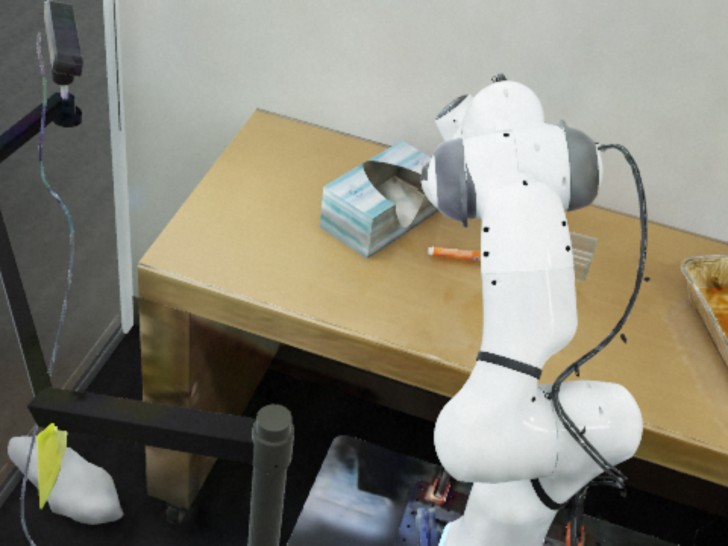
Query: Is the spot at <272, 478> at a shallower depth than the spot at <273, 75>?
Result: yes
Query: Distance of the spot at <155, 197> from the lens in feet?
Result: 8.4
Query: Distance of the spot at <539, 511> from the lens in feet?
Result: 4.3
